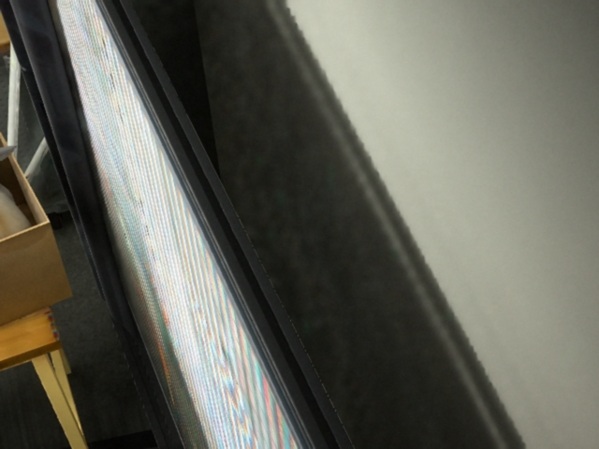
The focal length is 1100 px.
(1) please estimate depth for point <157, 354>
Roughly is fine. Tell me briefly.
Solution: Point <157, 354> sits 3.2 meters from the camera.
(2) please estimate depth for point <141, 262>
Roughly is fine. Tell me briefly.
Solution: Point <141, 262> sits 2.6 meters from the camera.
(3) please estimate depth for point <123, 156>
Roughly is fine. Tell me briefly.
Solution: Point <123, 156> sits 2.2 meters from the camera.
